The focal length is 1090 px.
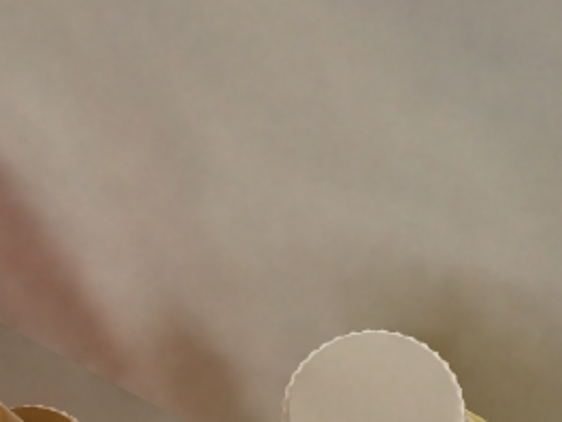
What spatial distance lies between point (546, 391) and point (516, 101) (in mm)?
92

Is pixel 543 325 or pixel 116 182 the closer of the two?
pixel 543 325

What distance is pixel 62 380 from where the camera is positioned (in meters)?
0.43

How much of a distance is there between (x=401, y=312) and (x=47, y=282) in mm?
163

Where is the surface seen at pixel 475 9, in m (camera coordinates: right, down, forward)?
(0.030, -0.031, 0.163)

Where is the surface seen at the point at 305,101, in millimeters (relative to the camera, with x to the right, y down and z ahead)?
(5, -21, 208)

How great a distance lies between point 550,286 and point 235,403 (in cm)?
17.9

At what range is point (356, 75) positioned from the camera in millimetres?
193

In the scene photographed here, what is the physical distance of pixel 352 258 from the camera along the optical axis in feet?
0.80

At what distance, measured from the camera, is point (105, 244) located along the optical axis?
1.052 feet

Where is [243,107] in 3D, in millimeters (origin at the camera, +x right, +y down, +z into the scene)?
(-7, -21, 222)

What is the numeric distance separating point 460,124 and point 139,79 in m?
0.08

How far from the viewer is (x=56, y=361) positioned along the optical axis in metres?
0.43

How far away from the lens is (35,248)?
1.170 feet

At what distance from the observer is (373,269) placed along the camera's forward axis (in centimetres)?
24.3

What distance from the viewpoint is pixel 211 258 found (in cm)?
28.7

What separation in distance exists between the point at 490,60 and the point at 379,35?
0.068ft

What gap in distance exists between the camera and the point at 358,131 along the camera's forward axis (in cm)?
20.5

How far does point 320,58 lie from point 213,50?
2.7cm

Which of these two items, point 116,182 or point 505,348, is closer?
point 505,348
